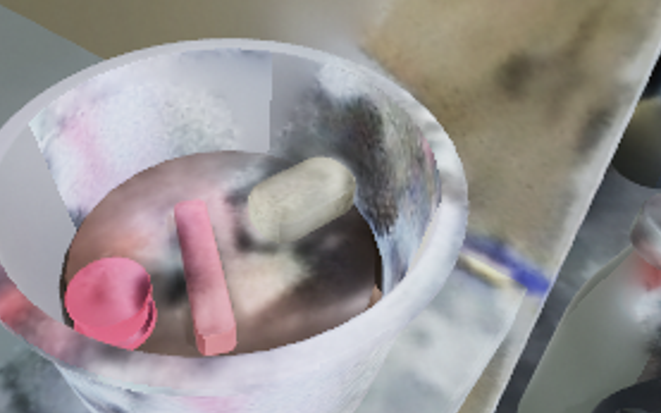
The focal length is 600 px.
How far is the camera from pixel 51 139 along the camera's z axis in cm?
12.8

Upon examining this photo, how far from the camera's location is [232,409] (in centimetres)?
9.7

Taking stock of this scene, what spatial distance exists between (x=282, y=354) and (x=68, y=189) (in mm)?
78

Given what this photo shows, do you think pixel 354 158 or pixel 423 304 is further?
pixel 354 158

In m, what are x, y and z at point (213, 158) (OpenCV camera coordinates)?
(-0.032, -0.013, 0.156)

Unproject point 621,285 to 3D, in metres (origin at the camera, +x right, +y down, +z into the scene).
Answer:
(0.113, 0.029, 0.270)

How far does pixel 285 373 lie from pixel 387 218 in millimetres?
65

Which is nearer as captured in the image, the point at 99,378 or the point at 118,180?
the point at 99,378

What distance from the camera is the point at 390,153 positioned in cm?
14.0

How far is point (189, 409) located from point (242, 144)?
83mm

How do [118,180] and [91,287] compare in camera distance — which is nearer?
[91,287]

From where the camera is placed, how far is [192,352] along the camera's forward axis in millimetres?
116

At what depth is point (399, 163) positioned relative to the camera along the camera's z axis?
13.7 cm

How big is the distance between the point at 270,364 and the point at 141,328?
4.1 centimetres

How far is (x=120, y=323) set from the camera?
4.25 inches

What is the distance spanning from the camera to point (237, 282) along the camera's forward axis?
0.422 ft

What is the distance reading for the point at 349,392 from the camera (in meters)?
0.115

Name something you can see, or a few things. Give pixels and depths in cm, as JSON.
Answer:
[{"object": "white round container", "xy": [32, 189], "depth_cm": 12.3}, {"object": "off-white rounded block", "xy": [318, 185], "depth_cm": 14.1}]
